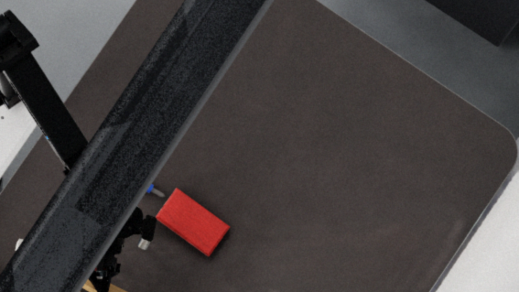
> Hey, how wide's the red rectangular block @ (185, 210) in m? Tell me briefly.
That'd be about 0.06 m.
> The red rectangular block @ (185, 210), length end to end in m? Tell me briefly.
My estimate is 0.12 m.
